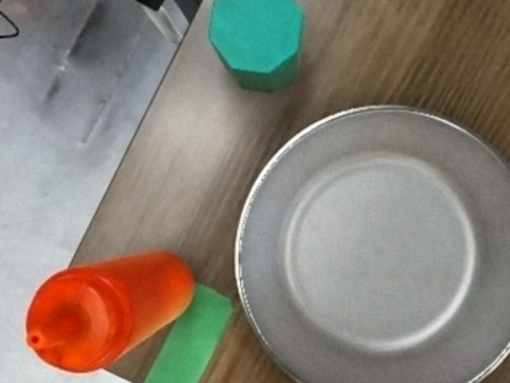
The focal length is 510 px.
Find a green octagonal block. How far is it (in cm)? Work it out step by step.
Pixel: (262, 47)
Edges: (210, 28), (302, 41)
Size in pixels = sqrt((302 - 210)^2 + (41 - 28)^2) = 93 px
Physical size ≈ 3.8 cm
Distance = focal length * physical size / size in pixels = 510 * 3.8 / 93 = 20.8 cm
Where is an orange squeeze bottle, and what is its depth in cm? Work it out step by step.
Pixel: (103, 300)
Edges: (79, 265), (135, 345)
Size in pixels = sqrt((135 - 79)^2 + (345 - 265)^2) = 98 px
Physical size ≈ 3.3 cm
Distance = focal length * physical size / size in pixels = 510 * 3.3 / 98 = 17.2 cm
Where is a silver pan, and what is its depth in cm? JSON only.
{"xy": [409, 197], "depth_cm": 25.1}
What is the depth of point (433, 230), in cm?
25.1
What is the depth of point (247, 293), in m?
0.228
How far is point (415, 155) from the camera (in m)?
0.246
